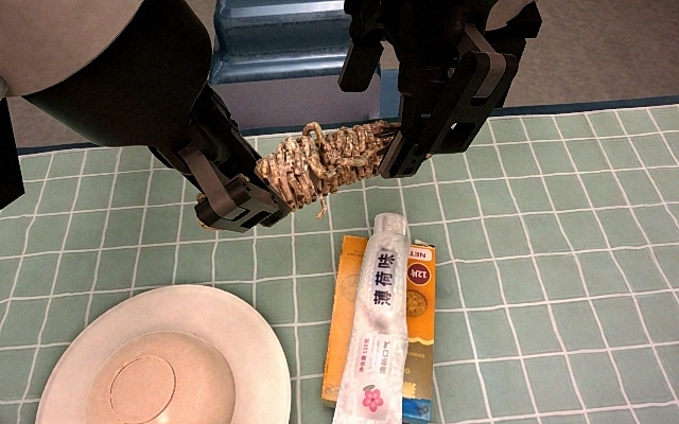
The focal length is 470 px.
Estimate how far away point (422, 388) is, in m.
0.376
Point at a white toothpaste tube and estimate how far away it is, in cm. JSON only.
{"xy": [373, 318], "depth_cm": 39.0}
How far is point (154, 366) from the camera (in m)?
0.358
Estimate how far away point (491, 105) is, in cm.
23.0
